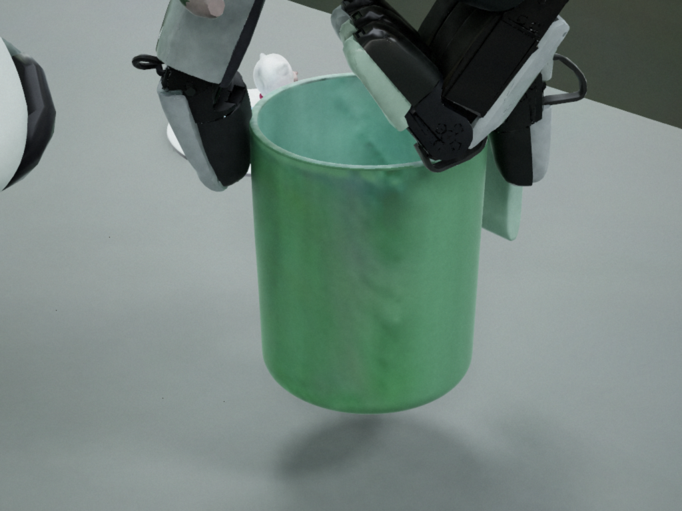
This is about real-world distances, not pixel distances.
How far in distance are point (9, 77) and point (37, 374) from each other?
1.312ft

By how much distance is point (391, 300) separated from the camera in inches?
26.07

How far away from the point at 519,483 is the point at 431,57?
0.191 metres

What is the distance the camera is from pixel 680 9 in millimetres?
1211

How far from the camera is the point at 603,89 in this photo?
1277 mm

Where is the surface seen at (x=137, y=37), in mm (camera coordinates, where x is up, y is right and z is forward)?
(128, -119, 1112)

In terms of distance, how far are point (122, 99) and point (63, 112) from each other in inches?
1.36

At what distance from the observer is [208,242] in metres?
0.886

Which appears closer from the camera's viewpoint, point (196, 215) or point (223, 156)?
point (223, 156)

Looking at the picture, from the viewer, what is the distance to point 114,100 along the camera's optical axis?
1031mm

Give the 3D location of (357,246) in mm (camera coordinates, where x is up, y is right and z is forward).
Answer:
(3, 6, 651)

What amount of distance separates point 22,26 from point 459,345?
522 millimetres

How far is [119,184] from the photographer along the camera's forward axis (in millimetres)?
940

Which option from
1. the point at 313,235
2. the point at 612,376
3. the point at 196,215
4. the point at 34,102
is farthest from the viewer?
the point at 196,215

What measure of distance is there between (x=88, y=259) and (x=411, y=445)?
0.209 meters

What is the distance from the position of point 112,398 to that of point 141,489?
6.5cm

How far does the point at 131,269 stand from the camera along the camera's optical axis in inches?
33.99

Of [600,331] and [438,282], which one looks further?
[600,331]

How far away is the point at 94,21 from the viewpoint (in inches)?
44.65

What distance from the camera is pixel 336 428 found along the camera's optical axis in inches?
29.48

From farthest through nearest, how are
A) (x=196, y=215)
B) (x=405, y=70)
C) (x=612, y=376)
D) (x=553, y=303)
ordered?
(x=196, y=215), (x=553, y=303), (x=612, y=376), (x=405, y=70)

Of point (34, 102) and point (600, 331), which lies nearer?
point (34, 102)

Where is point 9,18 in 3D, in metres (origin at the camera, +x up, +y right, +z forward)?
(0.143, -0.199, 1.139)
